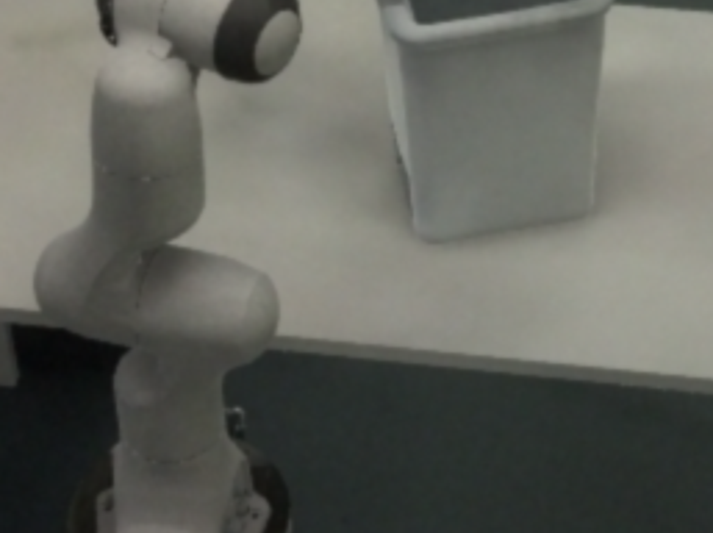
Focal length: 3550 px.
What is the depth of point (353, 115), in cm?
425.1
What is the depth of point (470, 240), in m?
4.093
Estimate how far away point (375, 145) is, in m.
4.212
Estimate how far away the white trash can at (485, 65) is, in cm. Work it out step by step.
Actual size ≈ 25.8 cm
Opposite edges: (386, 81), (604, 46)
Size in pixels = √((604 − 386)² + (81 − 46)²) = 221 px
Depth = focal length × actual size / size in pixels = 3550 × 25.8 / 221 = 414.4 cm
